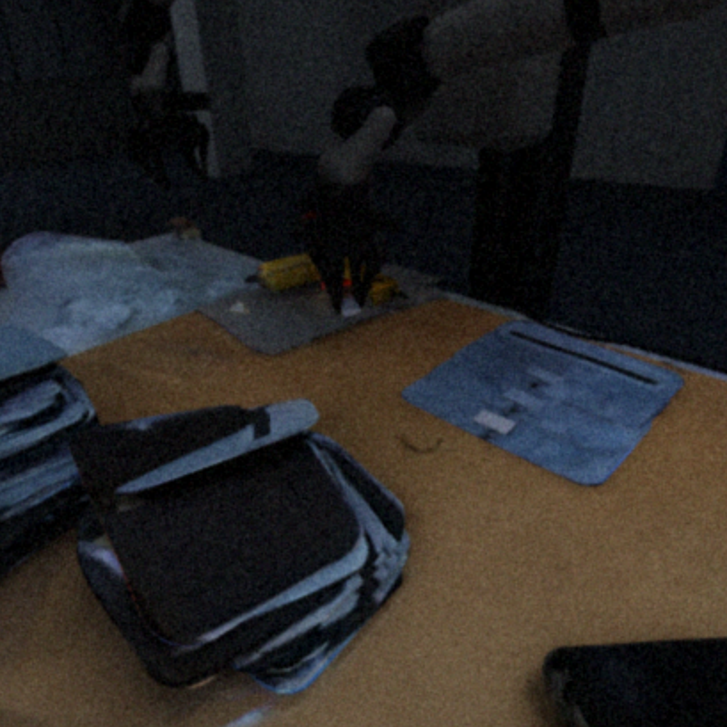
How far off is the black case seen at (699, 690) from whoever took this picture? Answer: 11 in.
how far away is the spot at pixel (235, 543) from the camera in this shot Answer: 12 in.
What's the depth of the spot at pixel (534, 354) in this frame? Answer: 24 in.
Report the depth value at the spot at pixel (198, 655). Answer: 11 in.
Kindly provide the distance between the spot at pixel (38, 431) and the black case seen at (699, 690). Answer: 17 in.
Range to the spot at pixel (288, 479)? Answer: 13 in.
